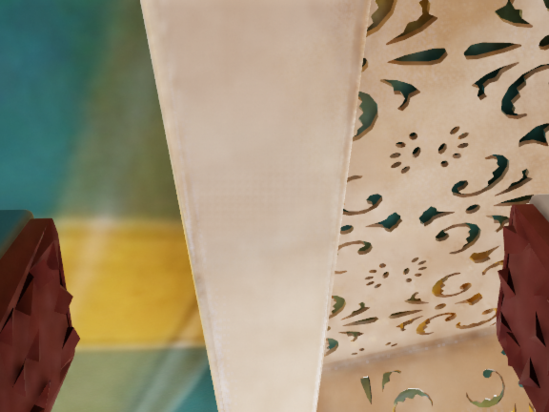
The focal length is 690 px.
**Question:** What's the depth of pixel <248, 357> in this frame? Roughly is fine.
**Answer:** around 4in

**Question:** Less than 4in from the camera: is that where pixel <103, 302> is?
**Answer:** no

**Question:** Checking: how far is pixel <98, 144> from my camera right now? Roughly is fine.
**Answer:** around 4in

